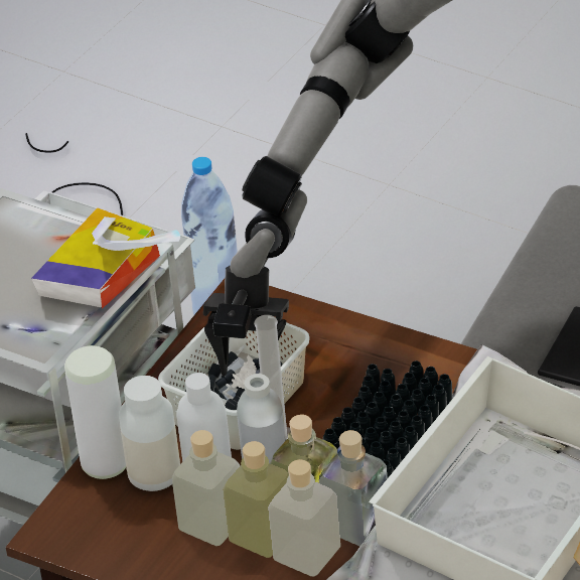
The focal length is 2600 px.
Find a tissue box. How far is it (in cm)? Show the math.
Pixel: (83, 270)
Edge pixels: (78, 228), (128, 284)
Size in pixels = sqrt((128 - 78)**2 + (284 - 228)**2) = 75 px
Actual size ~ 10.0 cm
Depth = focal length * actual size / size in pixels = 2600 * 10.0 / 75 = 346.7 cm
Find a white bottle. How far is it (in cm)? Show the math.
Pixel: (158, 449)
Edge pixels: (123, 448), (177, 441)
Size in pixels = sqrt((177 - 123)**2 + (448 - 441)**2) = 54 px
Actual size ~ 6.7 cm
Depth = focal length * actual size / size in pixels = 2600 * 6.7 / 54 = 322.6 cm
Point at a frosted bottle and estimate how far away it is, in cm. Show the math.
Pixel: (295, 538)
Edge pixels: (268, 520), (338, 515)
Size in pixels = sqrt((338 - 268)**2 + (520 - 515)**2) = 70 px
Actual size ~ 8.6 cm
Depth = focal length * actual size / size in pixels = 2600 * 8.6 / 70 = 319.4 cm
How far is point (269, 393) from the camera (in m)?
3.224
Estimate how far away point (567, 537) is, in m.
3.105
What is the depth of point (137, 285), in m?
3.400
